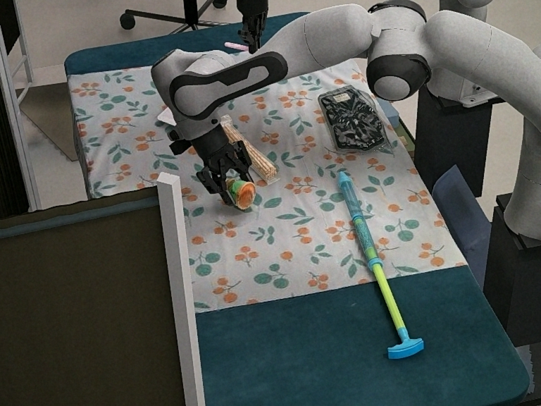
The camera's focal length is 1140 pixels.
camera to the long plastic toy tube seen at [368, 243] distance pls -> 236 cm
how far is it the long plastic toy tube seen at [368, 243] to the point at [162, 347] -> 83 cm
How far off is the point at [114, 327] from whoever took this picture? -> 157 cm
Tell me if the point at [184, 143] is beyond 100 cm from the camera. -> Yes
What's the z-distance of the point at [368, 211] from the camera? -> 248 cm
